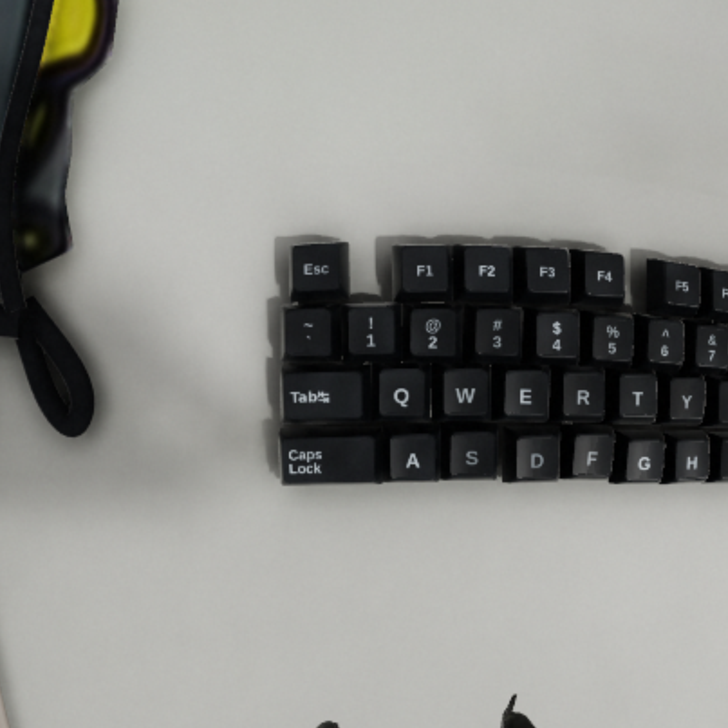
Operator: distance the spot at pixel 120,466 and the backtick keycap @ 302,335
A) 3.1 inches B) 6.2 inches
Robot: A
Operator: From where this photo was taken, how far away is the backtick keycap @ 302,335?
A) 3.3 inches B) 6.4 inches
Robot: B
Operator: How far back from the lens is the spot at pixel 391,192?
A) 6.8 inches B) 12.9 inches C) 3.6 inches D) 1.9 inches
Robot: A
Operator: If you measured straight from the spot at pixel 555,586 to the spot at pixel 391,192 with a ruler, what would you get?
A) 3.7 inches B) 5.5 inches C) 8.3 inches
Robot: B
